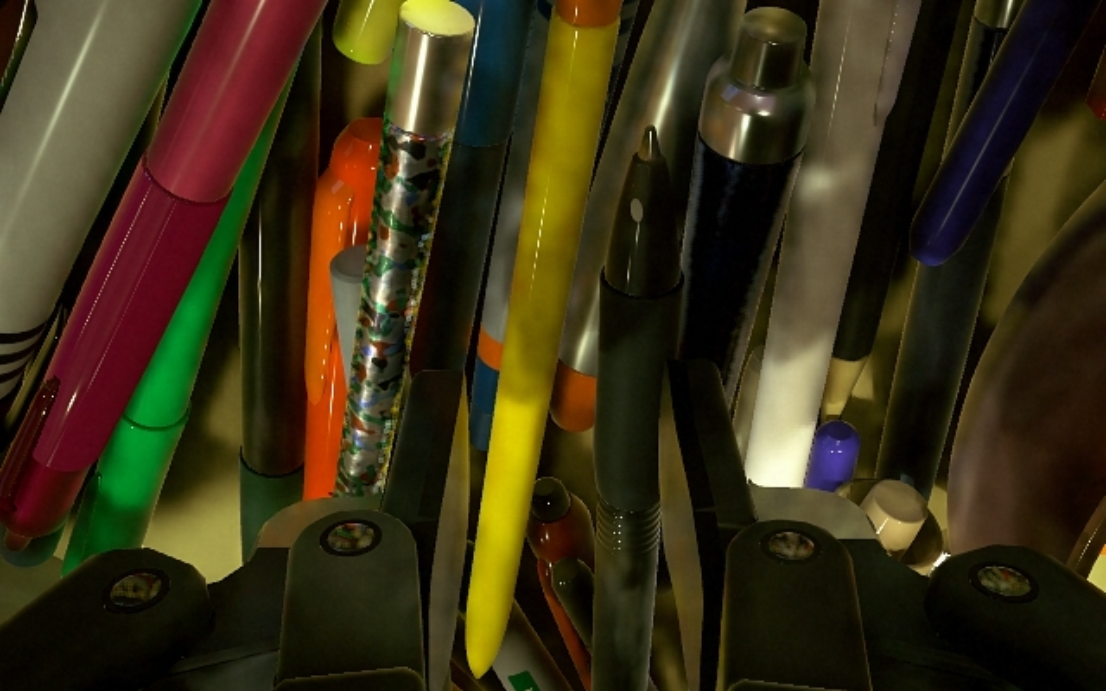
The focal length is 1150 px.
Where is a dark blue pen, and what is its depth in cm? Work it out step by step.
Pixel: (738, 218)
Endpoints: (689, 194), (786, 213)
Apparent size = sqrt((786 - 689)^2 + (213 - 194)^2) = 99 px
True size ≈ 1.2 cm
Depth = focal length * true size / apparent size = 1150 * 1.2 / 99 = 13.9 cm
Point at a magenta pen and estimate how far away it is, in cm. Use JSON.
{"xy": [234, 54], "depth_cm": 11.3}
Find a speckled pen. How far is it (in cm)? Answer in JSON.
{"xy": [410, 202], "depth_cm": 12.5}
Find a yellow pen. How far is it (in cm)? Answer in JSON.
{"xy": [526, 389], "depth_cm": 16.1}
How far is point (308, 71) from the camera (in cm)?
13.8
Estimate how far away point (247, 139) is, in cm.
12.2
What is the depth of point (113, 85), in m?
0.122
